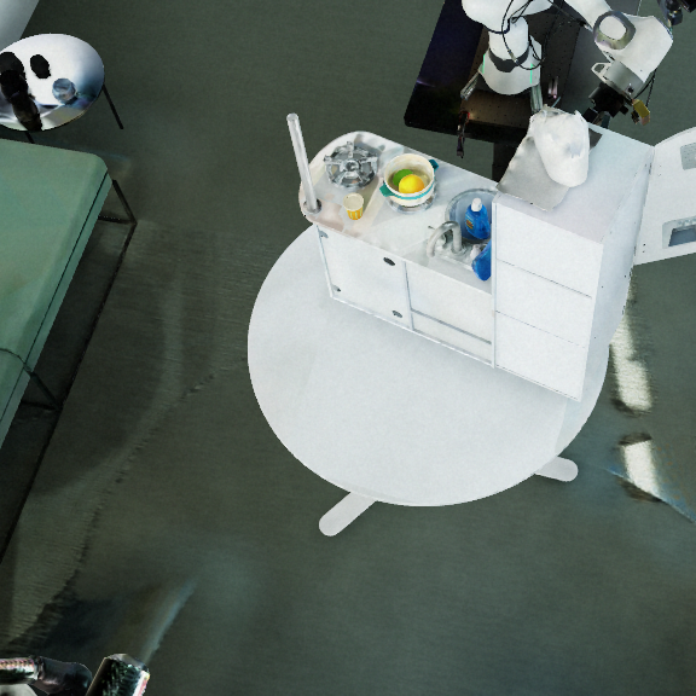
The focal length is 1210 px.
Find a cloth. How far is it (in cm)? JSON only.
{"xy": [563, 152], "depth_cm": 255.8}
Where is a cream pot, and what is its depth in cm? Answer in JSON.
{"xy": [429, 166], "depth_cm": 298.9}
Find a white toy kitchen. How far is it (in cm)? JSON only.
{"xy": [576, 286], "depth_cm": 271.5}
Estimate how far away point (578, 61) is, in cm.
372.3
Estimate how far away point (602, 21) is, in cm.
277.8
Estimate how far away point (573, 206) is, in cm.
256.8
